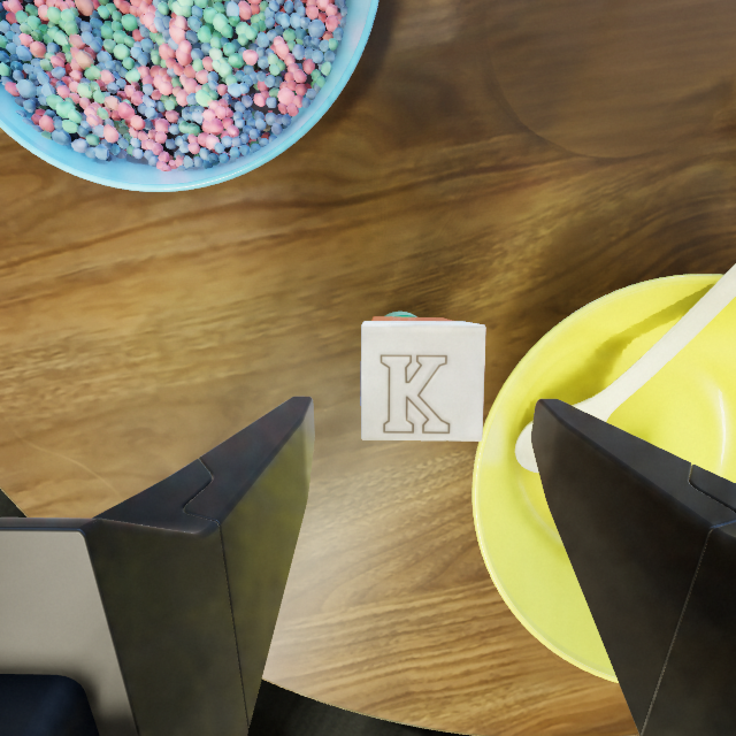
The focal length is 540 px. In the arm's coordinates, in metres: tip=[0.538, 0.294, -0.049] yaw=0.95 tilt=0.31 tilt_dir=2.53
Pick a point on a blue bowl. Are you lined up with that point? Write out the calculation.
Blue bowl: pixel (136, 174)
Going straight down, the gripper lands at: (416, 406)
Gap right in the image: about -0.108 m
Gap up in the image: about 0.077 m
Image right, in the arm's axes = (cos(yaw), sin(yaw)) = (cos(0.95), sin(0.95)) = (0.582, 0.813)
Image up, in the arm's axes = (-sin(yaw), cos(yaw)) = (-0.813, 0.582)
Move = gap right * image right + gap up * image up = -0.108 * (0.582, 0.813) + 0.077 * (-0.813, 0.582) = (-0.125, -0.043) m
Target = tip + move = (0.538, 0.294) + (-0.125, -0.043) = (0.413, 0.251) m
Distance to move = sqrt((-0.125)^2 + (-0.043)^2) = 0.132 m
Lined up (within 0.02 m)? 0.132 >= 0.02, so no
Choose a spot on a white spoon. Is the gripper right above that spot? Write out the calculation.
White spoon: pixel (618, 393)
Going straight down, the gripper lands at: (416, 406)
Gap right in the image: about 0.098 m
Gap up in the image: about -0.013 m (measured parallel to the ground, though from here the point appears above the landing spot)
Image right, in the arm's axes = (cos(yaw), sin(yaw)) = (cos(0.95), sin(0.95)) = (0.582, 0.813)
Image up, in the arm's axes = (-sin(yaw), cos(yaw)) = (-0.813, 0.582)
Move = gap right * image right + gap up * image up = 0.098 * (0.582, 0.813) + (-0.013) * (-0.813, 0.582) = (0.068, 0.072) m
Target = tip + move = (0.538, 0.294) + (0.068, 0.072) = (0.606, 0.366) m
Distance to move = sqrt(0.068^2 + 0.072^2) = 0.099 m
Lined up (within 0.02 m)? 0.099 >= 0.02, so no
